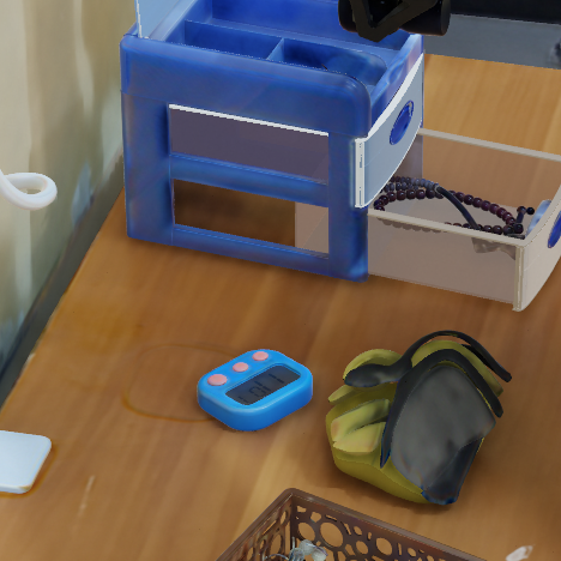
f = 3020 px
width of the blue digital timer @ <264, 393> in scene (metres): 0.07
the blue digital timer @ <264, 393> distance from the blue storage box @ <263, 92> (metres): 0.21
